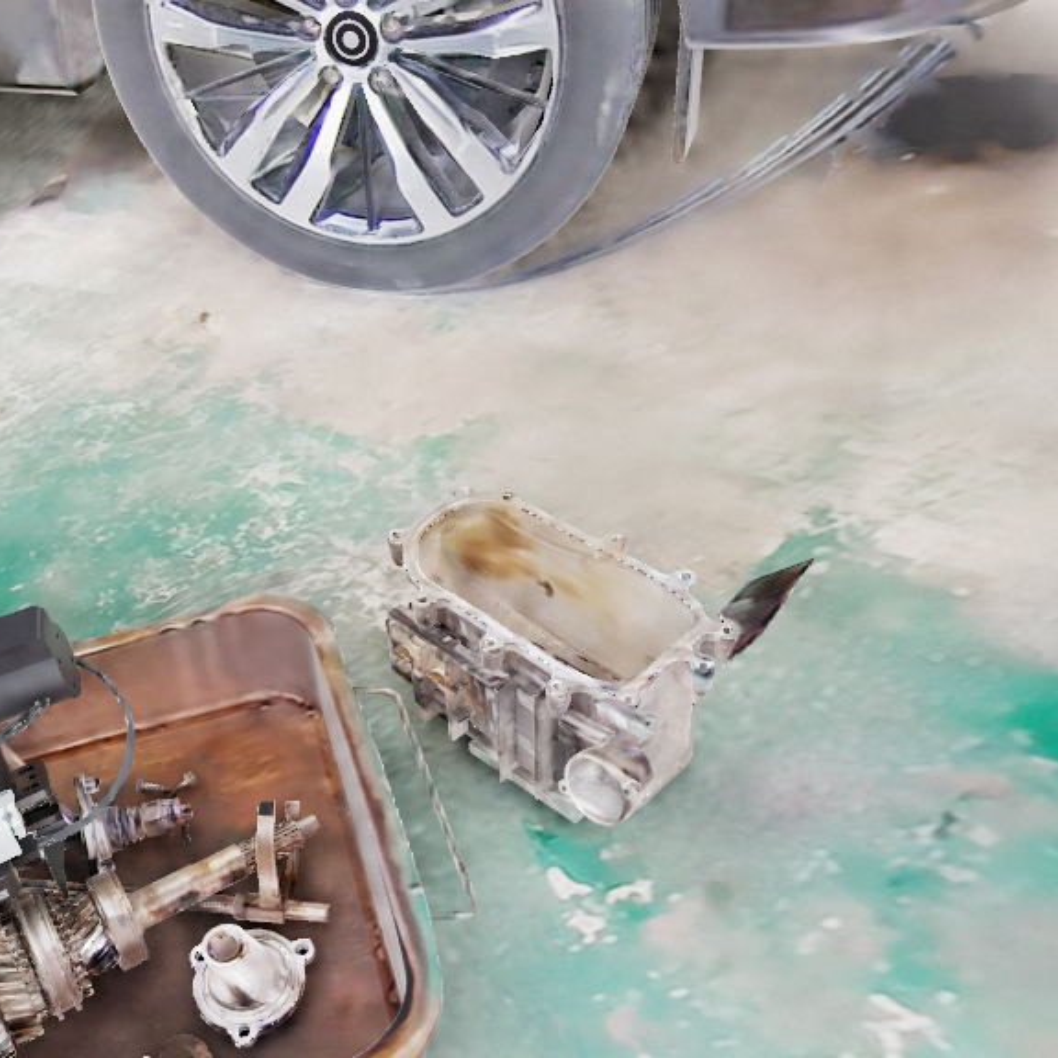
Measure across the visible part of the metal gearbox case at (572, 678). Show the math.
Actual size ≈ 21.6 cm
Opposite edges: (545, 802), (603, 538)
Size in pixels = √((603 - 545)² + (802 - 538)²) = 270 px
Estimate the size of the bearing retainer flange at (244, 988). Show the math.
Actual size ≈ 8.2 cm
Opposite edges: (233, 1040), (258, 929)
Size in pixels = √((258 - 233)² + (1040 - 929)²) = 114 px
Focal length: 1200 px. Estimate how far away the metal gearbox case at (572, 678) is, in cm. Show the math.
Distance from the camera = focal length · actual size / size in pixels = 1200 · 21.6 / 270 = 96.0 cm
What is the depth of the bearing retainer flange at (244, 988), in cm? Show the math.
Distance from the camera = focal length · actual size / size in pixels = 1200 · 8.2 / 114 = 86.3 cm
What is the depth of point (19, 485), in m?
1.36
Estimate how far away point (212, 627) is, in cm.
101.9
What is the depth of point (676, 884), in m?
0.90
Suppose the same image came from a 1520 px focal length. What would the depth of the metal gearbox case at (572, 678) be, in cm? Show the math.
Distance from the camera = focal length · actual size / size in pixels = 1520 · 21.6 / 270 = 121.6 cm
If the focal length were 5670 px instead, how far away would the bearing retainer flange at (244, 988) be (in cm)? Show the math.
Distance from the camera = focal length · actual size / size in pixels = 5670 · 8.2 / 114 = 407.8 cm
